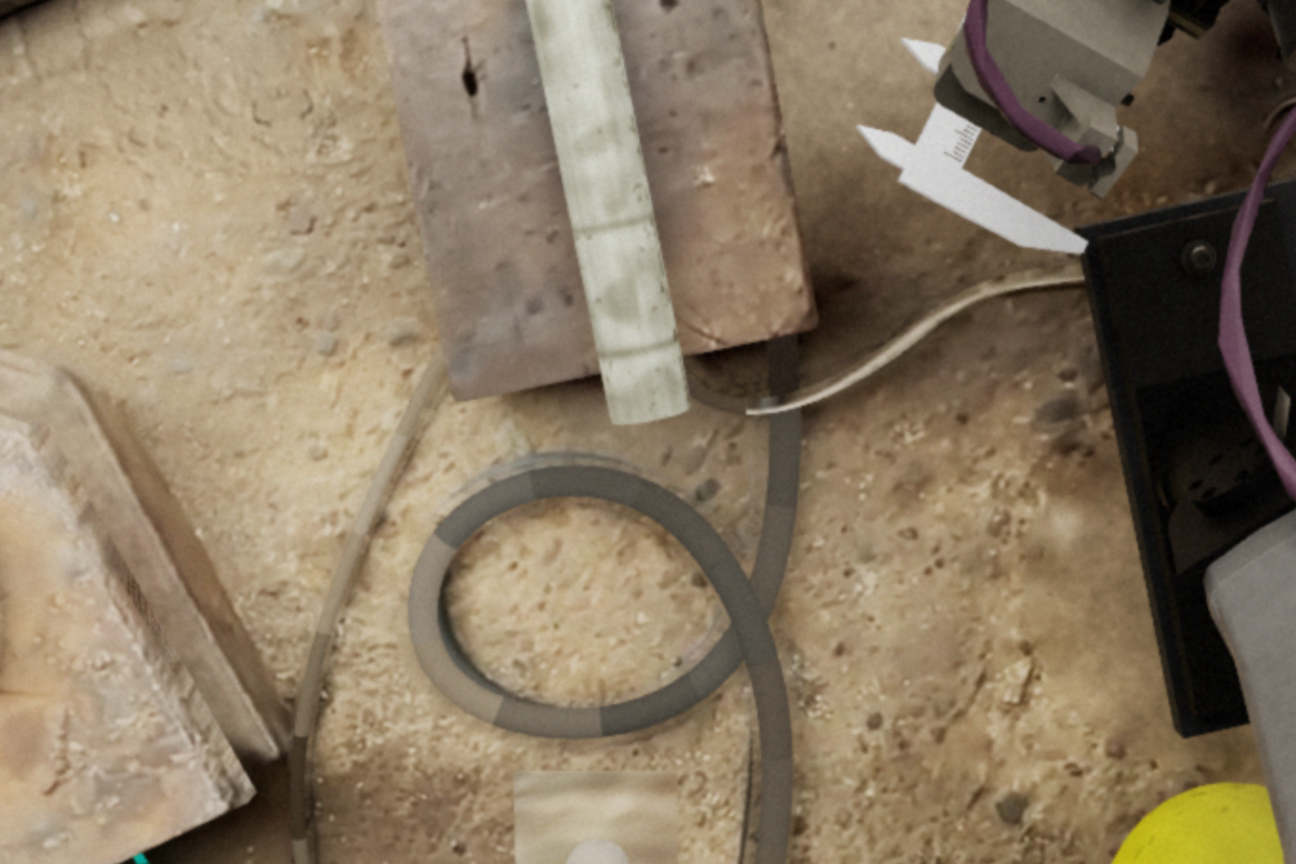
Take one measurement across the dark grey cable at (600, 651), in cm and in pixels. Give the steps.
Physical size: about 16.4 cm
Edge pixels: (413, 647), (778, 655)
Size in pixels = sqrt((778 - 413)^2 + (655 - 647)^2) = 365 px
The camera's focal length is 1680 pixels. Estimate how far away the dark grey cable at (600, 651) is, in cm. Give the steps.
Distance = focal length * physical size / size in pixels = 1680 * 16.4 / 365 = 75.5 cm
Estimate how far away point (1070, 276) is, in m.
0.753
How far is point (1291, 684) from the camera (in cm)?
49.0
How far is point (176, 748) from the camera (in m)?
0.689
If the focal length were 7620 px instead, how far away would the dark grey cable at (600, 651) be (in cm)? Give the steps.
Distance = focal length * physical size / size in pixels = 7620 * 16.4 / 365 = 342.4 cm
